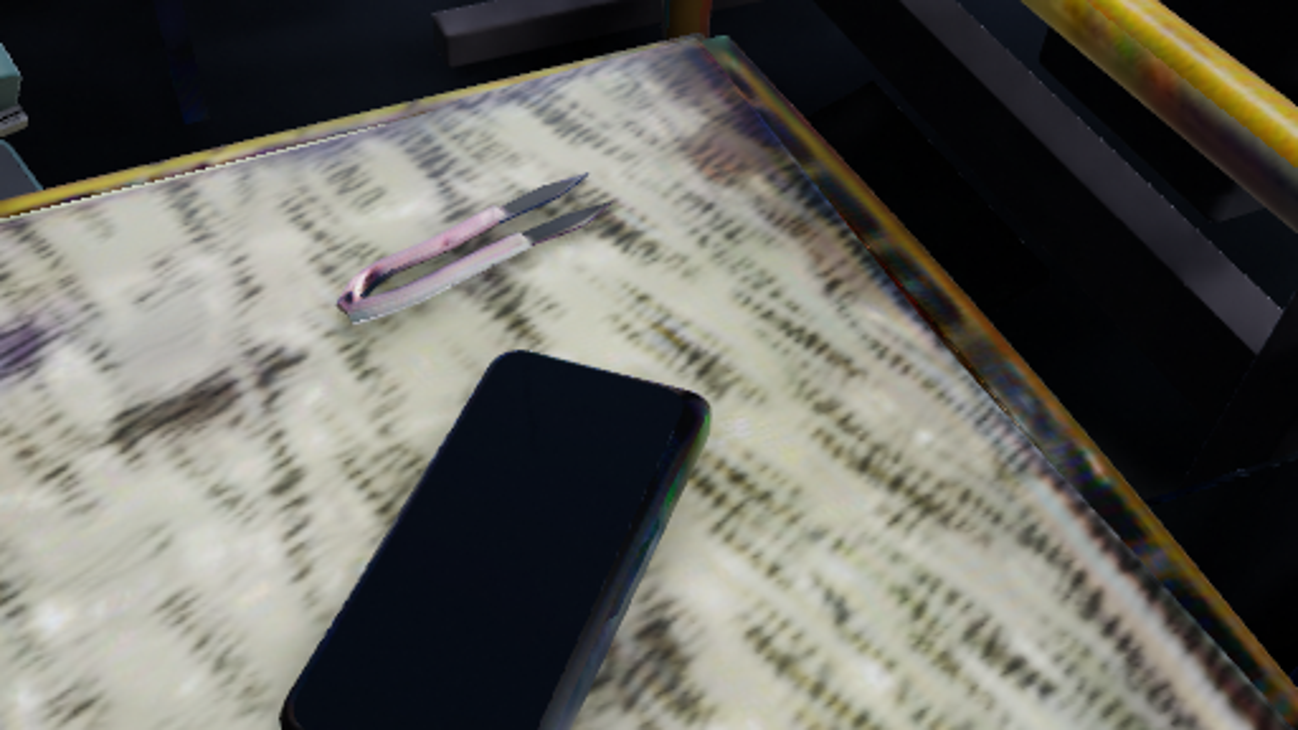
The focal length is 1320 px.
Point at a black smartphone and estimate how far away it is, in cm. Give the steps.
Location: (493, 551)
Endpoints: (398, 515), (619, 625)
Span in the image = sqrt((619 - 398)**2 + (625 - 515)**2) = 247 px
True span ~ 7.0 cm
Depth = focal length * true span / span in the image = 1320 * 7.0 / 247 = 37.4 cm
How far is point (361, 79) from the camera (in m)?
1.370
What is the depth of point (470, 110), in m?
0.516
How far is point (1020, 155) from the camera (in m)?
1.029
